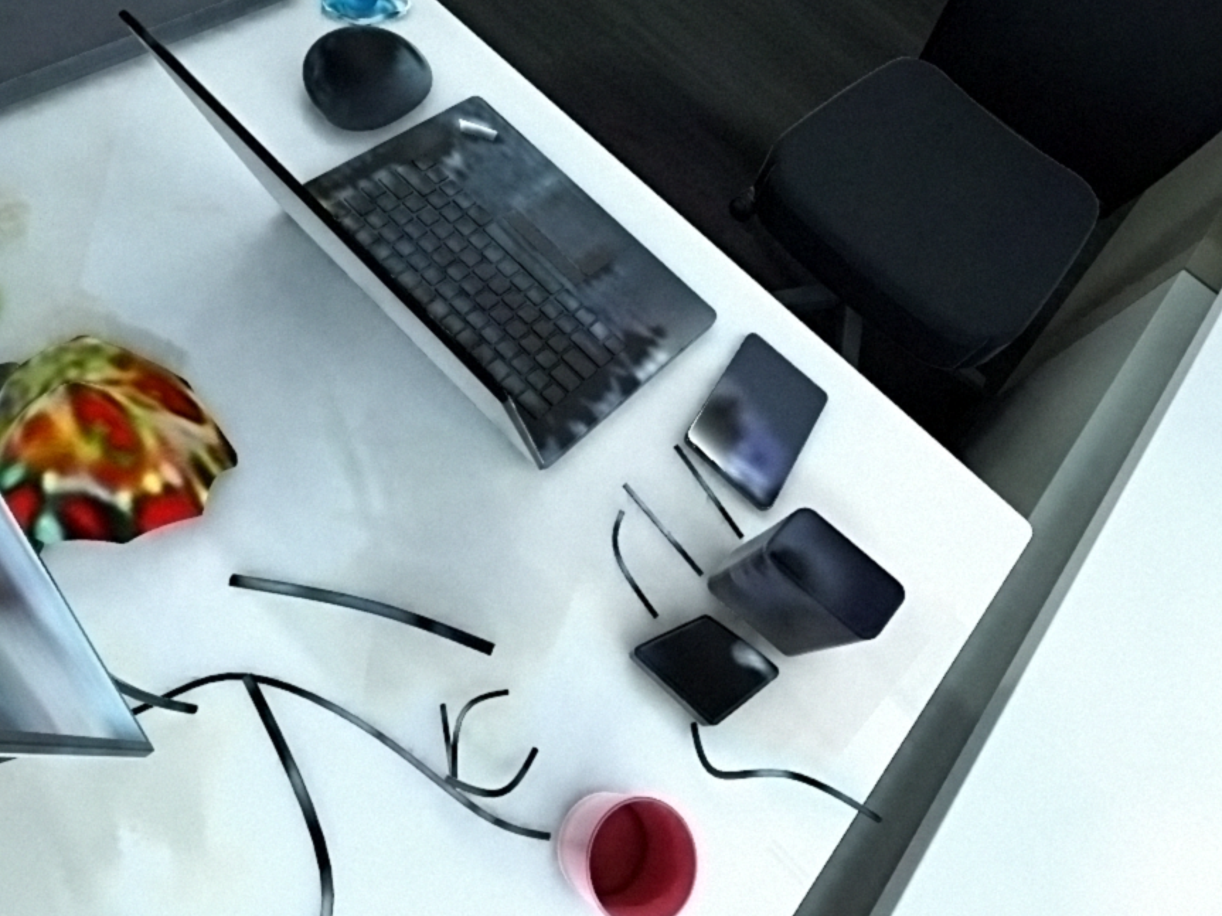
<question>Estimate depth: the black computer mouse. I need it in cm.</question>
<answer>70.4 cm</answer>
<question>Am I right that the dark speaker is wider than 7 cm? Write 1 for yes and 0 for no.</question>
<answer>1</answer>
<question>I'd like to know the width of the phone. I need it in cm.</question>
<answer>9.6 cm</answer>
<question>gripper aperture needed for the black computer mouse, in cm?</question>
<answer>11.9 cm</answer>
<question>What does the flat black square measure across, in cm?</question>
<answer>7.3 cm</answer>
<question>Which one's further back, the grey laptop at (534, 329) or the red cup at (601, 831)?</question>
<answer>The grey laptop</answer>
